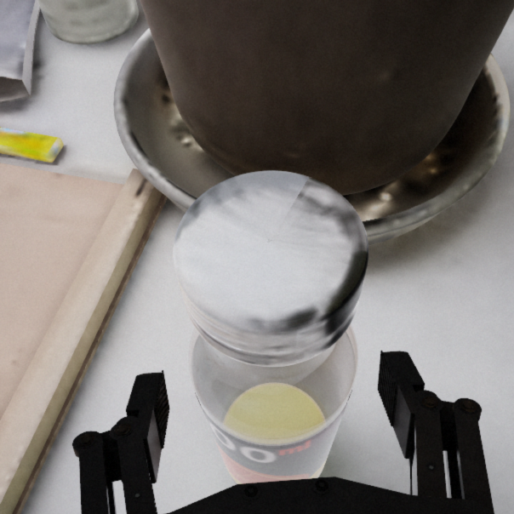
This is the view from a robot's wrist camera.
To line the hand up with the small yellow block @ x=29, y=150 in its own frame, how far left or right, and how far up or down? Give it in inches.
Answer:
Move 6.4 inches to the left and 0.6 inches up.
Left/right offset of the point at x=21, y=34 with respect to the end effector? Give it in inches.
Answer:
Estimate: 7.5 inches to the left.
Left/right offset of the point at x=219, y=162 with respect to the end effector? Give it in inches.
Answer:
Estimate: 0.9 inches to the left.
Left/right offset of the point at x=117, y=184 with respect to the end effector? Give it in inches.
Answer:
Estimate: 3.8 inches to the left.
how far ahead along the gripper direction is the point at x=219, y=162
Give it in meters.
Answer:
It's 0.203 meters.
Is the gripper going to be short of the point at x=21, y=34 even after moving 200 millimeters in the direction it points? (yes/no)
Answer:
yes
